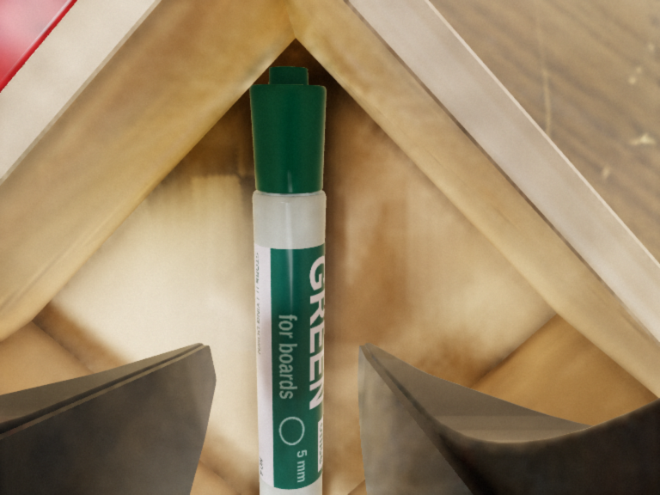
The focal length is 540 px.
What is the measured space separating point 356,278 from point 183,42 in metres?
0.09

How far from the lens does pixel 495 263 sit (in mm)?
143

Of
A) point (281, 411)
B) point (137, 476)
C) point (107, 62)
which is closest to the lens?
point (107, 62)

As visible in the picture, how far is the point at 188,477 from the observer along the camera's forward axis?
3.71 inches

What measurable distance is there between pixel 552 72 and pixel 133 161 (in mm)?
105

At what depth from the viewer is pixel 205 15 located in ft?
0.21

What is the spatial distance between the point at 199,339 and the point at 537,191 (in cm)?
11.3

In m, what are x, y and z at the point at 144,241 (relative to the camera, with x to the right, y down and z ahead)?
(-0.048, -0.002, 0.141)

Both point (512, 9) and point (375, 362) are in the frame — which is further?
point (512, 9)

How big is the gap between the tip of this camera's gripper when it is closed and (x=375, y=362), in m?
0.03

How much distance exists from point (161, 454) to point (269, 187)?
61 millimetres

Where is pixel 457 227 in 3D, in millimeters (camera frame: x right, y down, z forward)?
(33, -5, 141)

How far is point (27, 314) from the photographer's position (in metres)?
0.13

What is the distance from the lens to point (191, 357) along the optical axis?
94 millimetres

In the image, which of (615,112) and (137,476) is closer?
(137,476)

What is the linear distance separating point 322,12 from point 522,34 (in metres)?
0.09

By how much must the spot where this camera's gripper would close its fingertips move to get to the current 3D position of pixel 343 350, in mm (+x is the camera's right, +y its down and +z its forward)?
(13, 5, 37)

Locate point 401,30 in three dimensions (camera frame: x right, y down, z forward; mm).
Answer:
(7, -20, 50)

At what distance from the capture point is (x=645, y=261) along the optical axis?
5.6 centimetres

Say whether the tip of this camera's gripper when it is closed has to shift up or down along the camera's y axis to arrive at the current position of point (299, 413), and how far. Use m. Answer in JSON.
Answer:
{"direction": "down", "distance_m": 0.018}

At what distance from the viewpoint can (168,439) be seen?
0.271 feet

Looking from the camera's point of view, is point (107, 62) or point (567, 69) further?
point (567, 69)

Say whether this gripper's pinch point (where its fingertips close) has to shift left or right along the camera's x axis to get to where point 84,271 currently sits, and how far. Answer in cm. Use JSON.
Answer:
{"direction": "left", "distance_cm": 5.6}

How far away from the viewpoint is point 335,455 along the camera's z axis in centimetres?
15.6

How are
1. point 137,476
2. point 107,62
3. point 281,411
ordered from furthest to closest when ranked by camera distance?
point 281,411
point 137,476
point 107,62

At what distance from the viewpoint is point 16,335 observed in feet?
0.45
